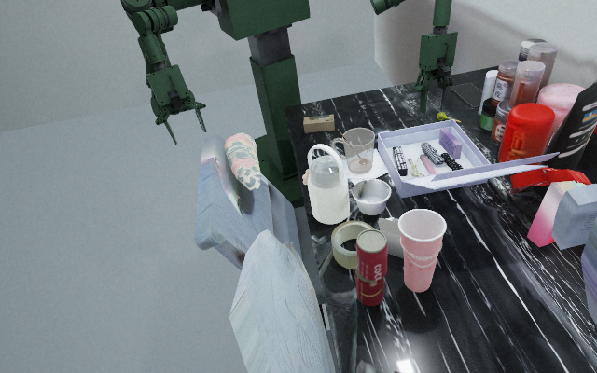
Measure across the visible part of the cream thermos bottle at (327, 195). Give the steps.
Physical span ≈ 9.4 cm
Edges: (309, 197), (348, 194)
Span in pixels = sqrt((348 - 309)^2 + (197 - 194)^2) = 39 px
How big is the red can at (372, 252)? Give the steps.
Physical span ≈ 9.6 cm
Edges: (372, 229), (372, 280)
Span in pixels = 280 - 229 = 51 px
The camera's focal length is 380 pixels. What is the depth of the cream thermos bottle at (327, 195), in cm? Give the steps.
Distance from the camera = focal length * physical span / span in pixels = 380 * 9.4 / 39 = 91.6 cm
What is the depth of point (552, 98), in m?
0.94
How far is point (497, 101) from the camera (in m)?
1.08
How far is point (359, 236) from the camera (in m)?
0.68
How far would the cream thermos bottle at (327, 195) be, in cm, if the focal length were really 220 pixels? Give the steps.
Distance from the camera = focal length * physical span / span in pixels = 220 * 9.4 / 39 = 53.0 cm
